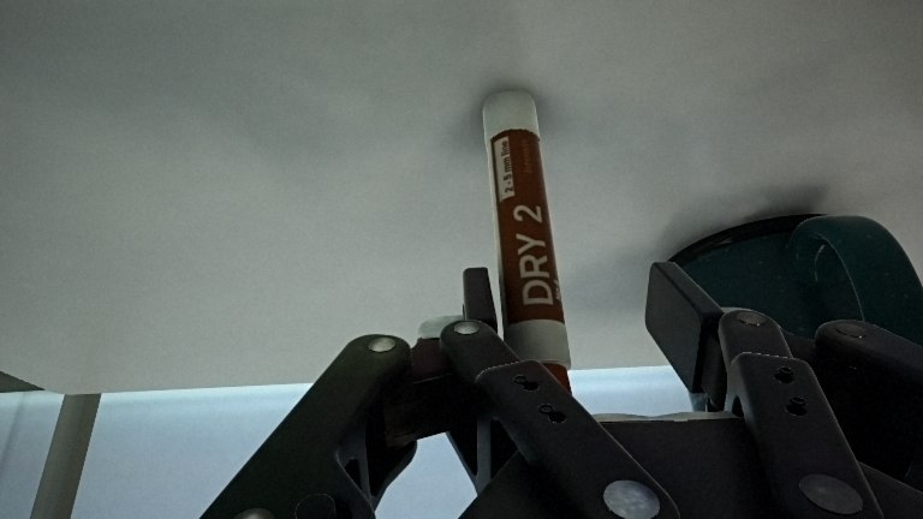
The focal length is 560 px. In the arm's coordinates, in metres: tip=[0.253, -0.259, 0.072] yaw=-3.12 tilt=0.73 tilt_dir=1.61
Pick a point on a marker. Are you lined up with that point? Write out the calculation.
Marker: pixel (510, 112)
Going straight down, the gripper lands at: (539, 126)
Gap right in the picture ~ -0.014 m
Gap up in the picture ~ 0.020 m
Picture right, in the arm's axes = (cos(yaw), sin(yaw)) = (cos(-3.12), sin(-3.12)) = (-1.000, -0.022)
Picture up, in the arm's axes = (-sin(yaw), cos(yaw)) = (0.022, -1.000)
Move = gap right * picture right + gap up * picture up = -0.014 * (-1.000, -0.022) + 0.020 * (0.022, -1.000) = (0.014, -0.020) m
New position = tip + move = (0.253, -0.259) + (0.014, -0.020) = (0.267, -0.279) m
Length of the move = sqrt(0.014**2 + (-0.020)**2) = 0.024 m
Lined up (within 0.02 m)? 0.024 >= 0.02, so no
